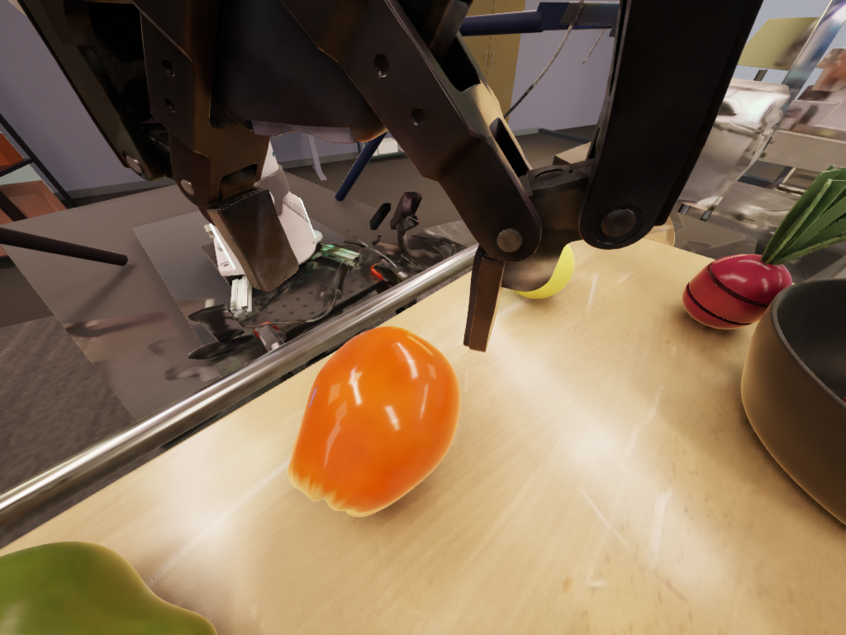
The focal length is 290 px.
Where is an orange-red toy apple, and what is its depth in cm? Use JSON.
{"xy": [401, 436], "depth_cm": 11.3}
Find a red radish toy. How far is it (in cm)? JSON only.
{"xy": [736, 273], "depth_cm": 20.6}
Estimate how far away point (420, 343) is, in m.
0.135
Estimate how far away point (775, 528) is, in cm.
13.9
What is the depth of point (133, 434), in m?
0.205
